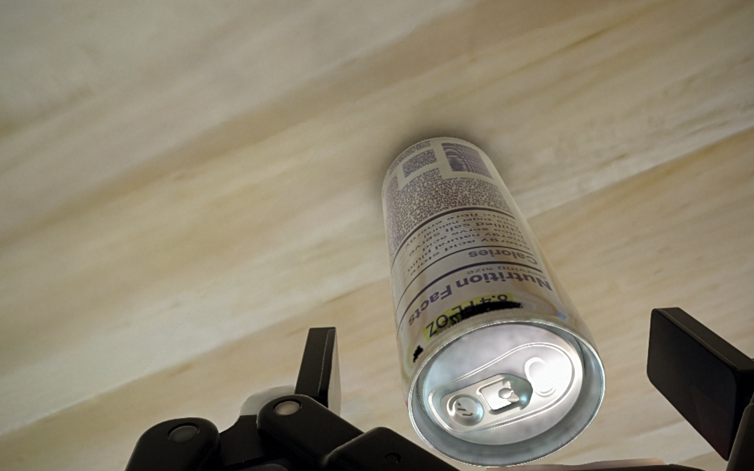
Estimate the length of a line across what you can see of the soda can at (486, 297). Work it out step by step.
True size ≈ 4.8 cm
Opposite edges: (394, 329), (558, 274)
Size in pixels = √((558 - 394)² + (329 - 274)²) = 173 px
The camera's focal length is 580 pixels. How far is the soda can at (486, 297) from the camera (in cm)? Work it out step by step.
Depth = focal length · true size / size in pixels = 580 · 4.8 / 173 = 16.1 cm
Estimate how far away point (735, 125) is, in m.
0.258
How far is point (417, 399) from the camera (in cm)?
15.5
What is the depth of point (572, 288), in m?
0.295
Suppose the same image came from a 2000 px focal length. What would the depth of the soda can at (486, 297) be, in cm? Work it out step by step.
Depth = focal length · true size / size in pixels = 2000 · 4.8 / 173 = 55.5 cm
